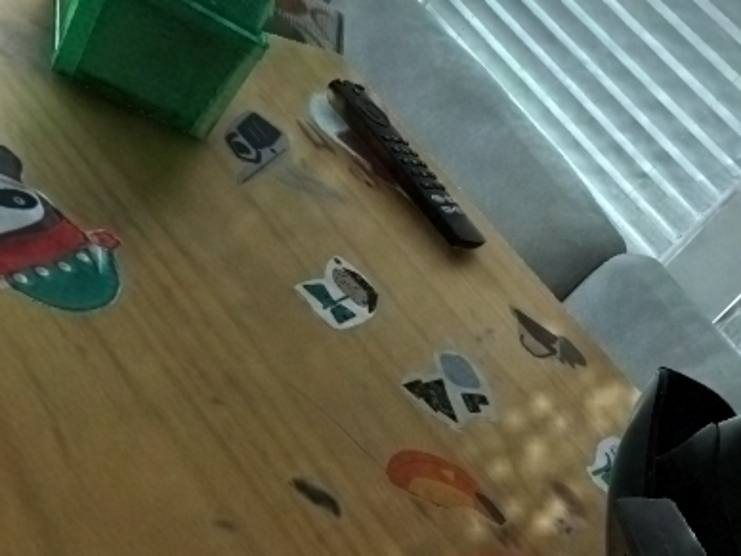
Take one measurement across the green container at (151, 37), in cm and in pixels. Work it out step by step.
Real size ≈ 9.9 cm
Opposite edges: (53, 37), (267, 37)
Size in the image = 267 − 53 = 214 px
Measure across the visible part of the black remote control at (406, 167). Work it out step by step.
Real size ≈ 15.6 cm
Opposite edges: (332, 80), (474, 248)
Size in the image = √((474 − 332)² + (248 − 80)²) = 220 px
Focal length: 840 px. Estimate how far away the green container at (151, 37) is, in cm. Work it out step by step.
Depth = focal length × real size / size in the image = 840 × 9.9 / 214 = 38.9 cm
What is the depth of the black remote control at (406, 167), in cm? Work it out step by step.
Depth = focal length × real size / size in the image = 840 × 15.6 / 220 = 59.6 cm
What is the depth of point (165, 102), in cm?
42.2
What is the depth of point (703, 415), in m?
0.261
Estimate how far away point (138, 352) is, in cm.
30.7
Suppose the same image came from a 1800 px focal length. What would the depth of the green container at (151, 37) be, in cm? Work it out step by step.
Depth = focal length × real size / size in the image = 1800 × 9.9 / 214 = 83.3 cm
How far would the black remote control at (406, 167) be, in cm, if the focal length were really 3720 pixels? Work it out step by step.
Depth = focal length × real size / size in the image = 3720 × 15.6 / 220 = 263.8 cm
